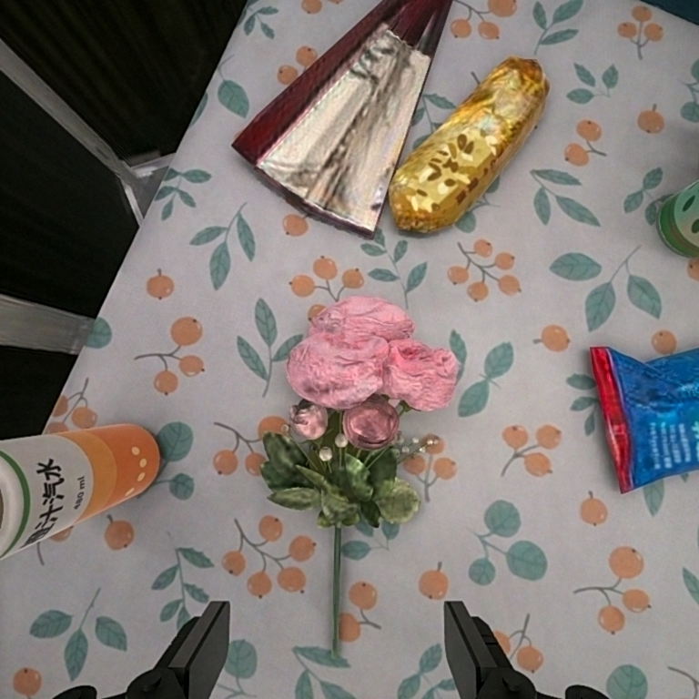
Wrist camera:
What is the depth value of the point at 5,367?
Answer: It's about 537 millimeters away.
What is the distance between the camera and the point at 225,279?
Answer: Maybe 345 millimeters.
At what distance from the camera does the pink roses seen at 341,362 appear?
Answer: I'd say 218 millimeters.
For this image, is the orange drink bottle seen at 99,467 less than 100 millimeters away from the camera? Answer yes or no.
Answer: No
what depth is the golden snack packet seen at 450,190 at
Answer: Maybe 326 millimeters.
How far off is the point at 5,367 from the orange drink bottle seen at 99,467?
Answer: Just about 451 millimeters.
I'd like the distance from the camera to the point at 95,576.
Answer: 318 millimeters or so.
